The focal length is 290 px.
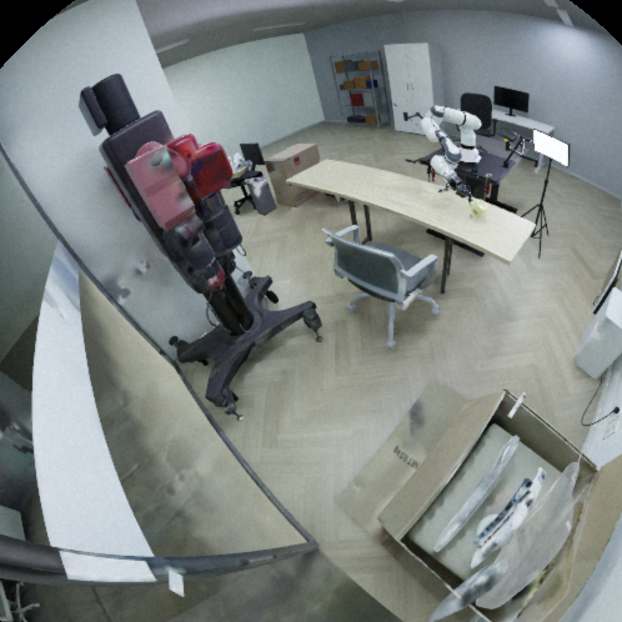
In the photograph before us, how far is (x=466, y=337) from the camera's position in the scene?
1777 mm

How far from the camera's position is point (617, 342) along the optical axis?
1.032m

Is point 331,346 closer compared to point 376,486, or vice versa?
point 376,486

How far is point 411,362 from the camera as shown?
176.1 cm

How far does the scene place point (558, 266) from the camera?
6.511 feet

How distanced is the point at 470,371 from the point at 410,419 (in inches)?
20.02

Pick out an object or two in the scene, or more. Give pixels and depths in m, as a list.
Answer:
- air cleaner [606, 347]: 1.122 m
- open container [547, 532]: 0.503 m
- gray chair [351, 260]: 1.561 m
- screen [613, 279]: 1.200 m

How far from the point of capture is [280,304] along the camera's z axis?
2382mm

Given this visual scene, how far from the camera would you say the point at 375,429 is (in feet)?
5.040

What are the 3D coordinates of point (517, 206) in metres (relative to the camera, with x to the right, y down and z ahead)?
(2.370, -1.297, 2.677)

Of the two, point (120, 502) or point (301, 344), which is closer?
point (120, 502)

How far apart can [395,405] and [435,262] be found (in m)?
0.847

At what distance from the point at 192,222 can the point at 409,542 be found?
1.737 metres

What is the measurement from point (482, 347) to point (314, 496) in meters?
1.412

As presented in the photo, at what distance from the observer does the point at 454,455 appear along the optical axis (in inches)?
37.64

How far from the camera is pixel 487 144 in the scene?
2.194 metres

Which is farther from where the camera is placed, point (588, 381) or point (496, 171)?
point (496, 171)

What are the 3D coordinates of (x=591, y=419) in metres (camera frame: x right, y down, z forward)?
(1.776, 0.617, 1.139)
